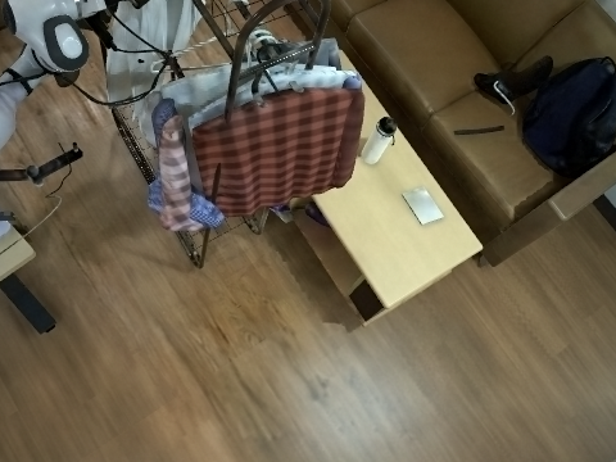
The distance from the camera to the light blue shirt at pixel <336, 76> is 1.48 m.
Relative to the camera, the spot at pixel <342, 8> is deeper than the white water bottle at pixel <377, 143> by 0.46 m.
Subtracting the depth of the backpack at pixel <596, 108> from that of the spot at pixel <63, 123> gives 0.38 m.
The range from the camera to the pale blue notebook at pixel <419, 207> is 2.39 m.
The direct distance between the pale blue notebook at pixel <419, 207> and the light blue shirt at pixel <336, 76> works out to 1.03 m.
The distance from the camera to the spot at pixel <535, 69> is 2.49 m.
